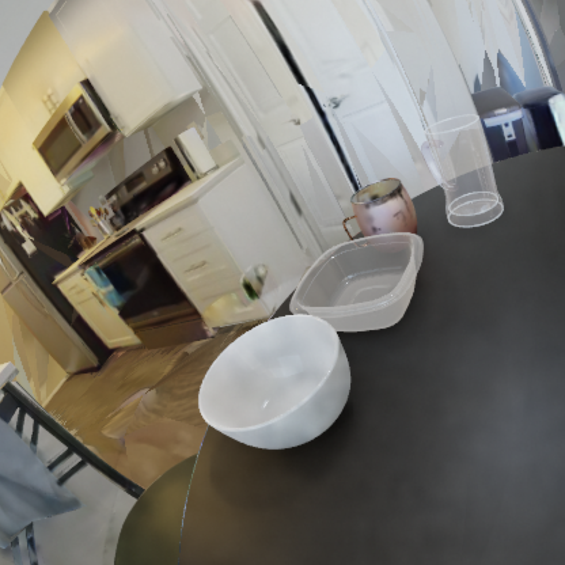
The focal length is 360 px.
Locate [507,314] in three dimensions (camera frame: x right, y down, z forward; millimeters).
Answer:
(246, 30, 344)

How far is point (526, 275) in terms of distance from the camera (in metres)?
0.373

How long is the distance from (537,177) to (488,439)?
52.1 centimetres

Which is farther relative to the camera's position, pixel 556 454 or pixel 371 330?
pixel 371 330

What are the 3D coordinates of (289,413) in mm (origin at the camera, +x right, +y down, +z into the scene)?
(7, 107, 284)

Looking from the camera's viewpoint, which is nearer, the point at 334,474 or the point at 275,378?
the point at 334,474

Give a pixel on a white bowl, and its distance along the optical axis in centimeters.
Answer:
(287, 367), 42.7 centimeters

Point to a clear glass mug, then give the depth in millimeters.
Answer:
(466, 188), 482 millimeters

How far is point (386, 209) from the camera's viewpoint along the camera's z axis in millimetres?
516

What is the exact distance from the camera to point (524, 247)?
411 mm

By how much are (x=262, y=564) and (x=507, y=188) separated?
66.7cm

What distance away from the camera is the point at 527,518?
0.579 ft

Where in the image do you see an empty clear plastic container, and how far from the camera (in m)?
(370, 296), 0.499 m

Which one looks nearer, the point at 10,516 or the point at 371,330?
the point at 371,330

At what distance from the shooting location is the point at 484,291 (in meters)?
0.392

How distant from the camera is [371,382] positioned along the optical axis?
371 mm

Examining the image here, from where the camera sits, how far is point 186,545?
290mm

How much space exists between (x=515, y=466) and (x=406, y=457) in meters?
0.096

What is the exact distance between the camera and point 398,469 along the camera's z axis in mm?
270

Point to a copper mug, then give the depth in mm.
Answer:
[393, 211], 516 mm
